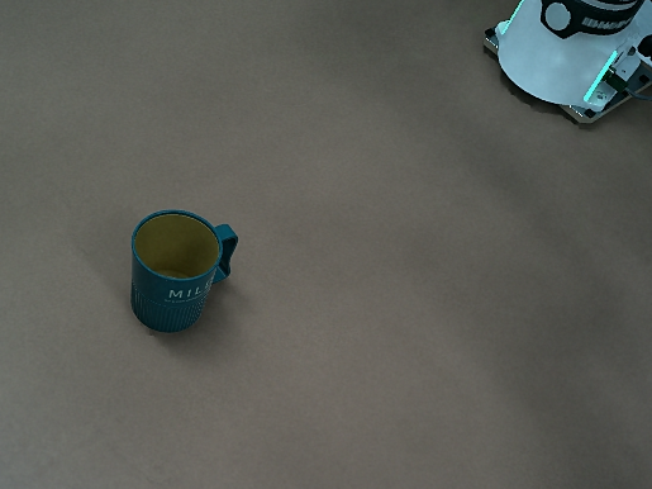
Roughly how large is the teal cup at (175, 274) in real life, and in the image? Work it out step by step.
Actual span ≈ 12.0 cm
Opposite edges: (161, 331), (191, 213)
Apparent span = √((191 - 161)² + (331 - 213)²) = 122 px
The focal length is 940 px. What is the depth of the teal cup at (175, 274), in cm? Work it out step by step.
Distance from the camera = focal length · actual span / apparent span = 940 · 12.0 / 122 = 92.5 cm
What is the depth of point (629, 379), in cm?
100.9
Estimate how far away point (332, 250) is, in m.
1.03
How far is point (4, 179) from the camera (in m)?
1.00
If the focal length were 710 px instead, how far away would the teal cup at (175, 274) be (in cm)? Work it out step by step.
Distance from the camera = focal length · actual span / apparent span = 710 · 12.0 / 122 = 69.8 cm
